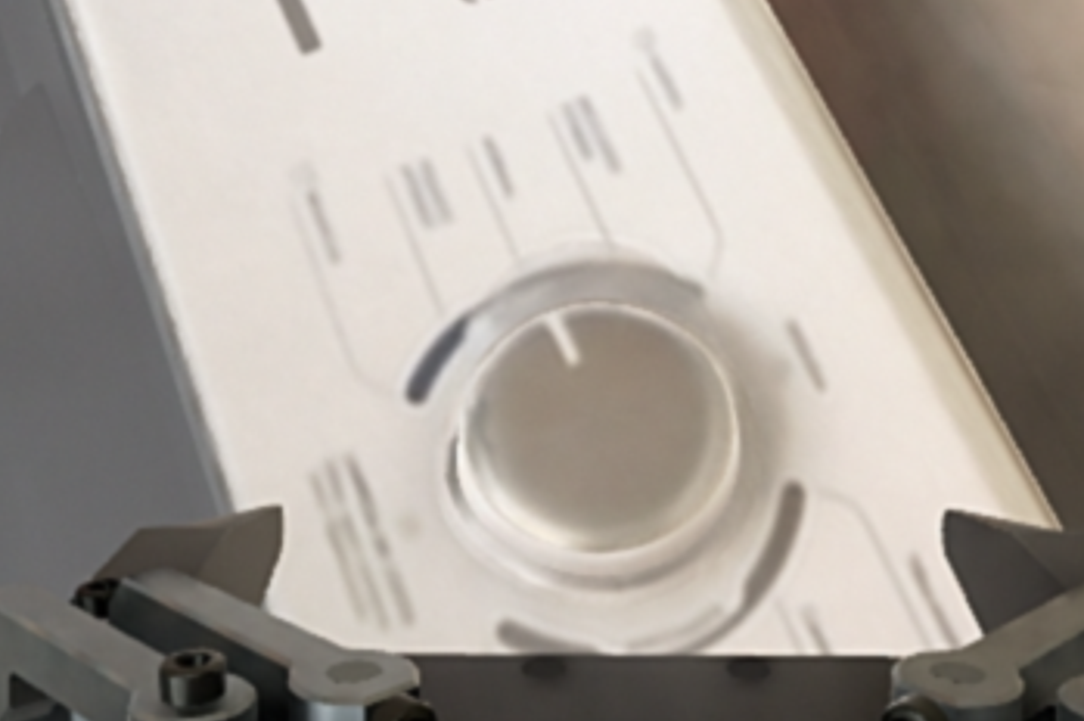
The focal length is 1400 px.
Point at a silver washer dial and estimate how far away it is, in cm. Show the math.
Position in the image: (588, 405)
Endpoints: (531, 596), (672, 314)
Span in pixels = sqrt((672 - 531)^2 + (596 - 314)^2) = 315 px
Actual span ≈ 6.8 cm
Depth = focal length * actual span / span in pixels = 1400 * 6.8 / 315 = 30.2 cm
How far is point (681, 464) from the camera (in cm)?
29.2
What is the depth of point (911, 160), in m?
0.540
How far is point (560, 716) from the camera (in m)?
0.126
